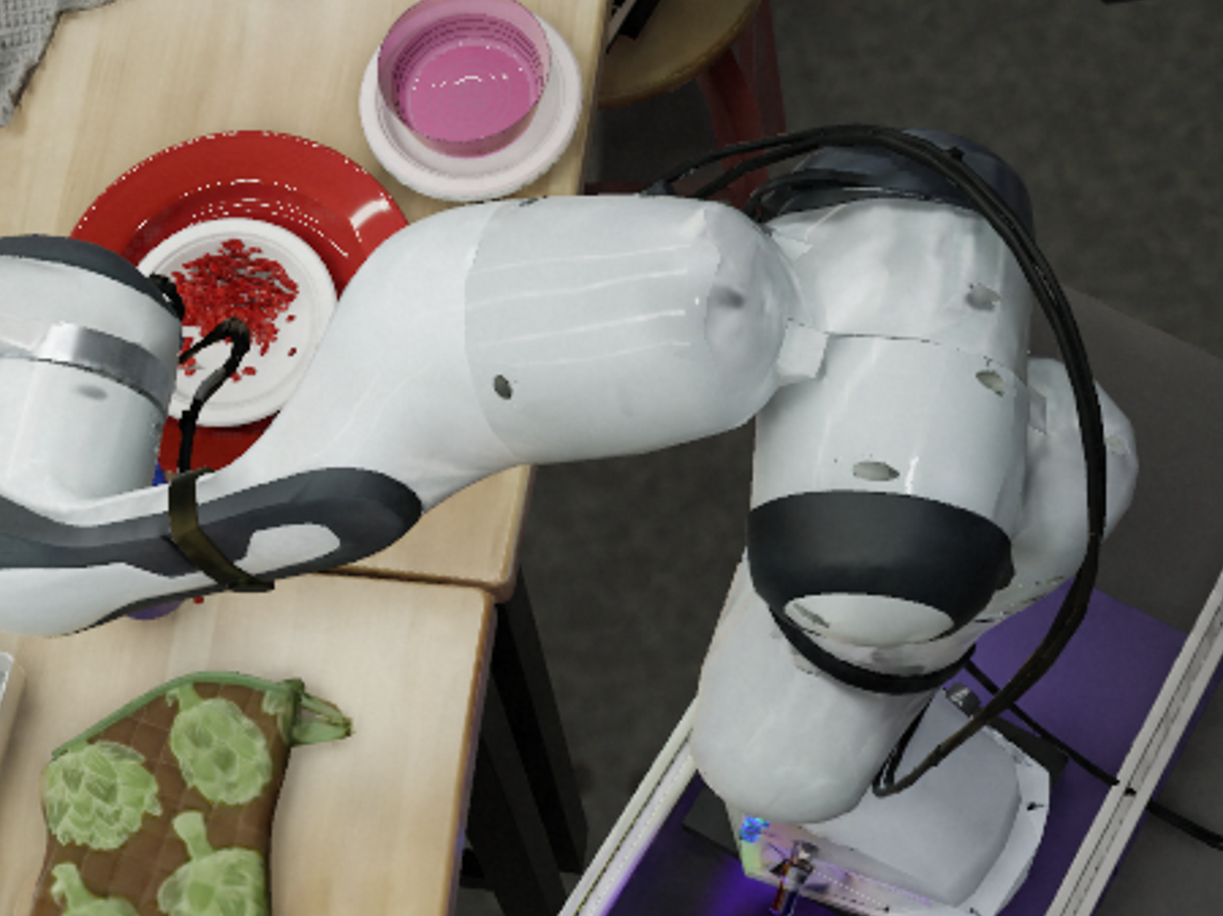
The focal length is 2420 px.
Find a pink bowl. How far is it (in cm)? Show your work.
Location: (466, 112)
Edge pixels: (407, 10), (526, 130)
Apparent span = sqrt((526 - 407)^2 + (130 - 10)^2) = 169 px
True span ≈ 12.0 cm
Distance = focal length * true span / apparent span = 2420 * 12.0 / 169 = 171.8 cm
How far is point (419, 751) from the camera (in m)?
1.561
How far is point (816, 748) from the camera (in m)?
1.244
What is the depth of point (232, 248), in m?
1.664
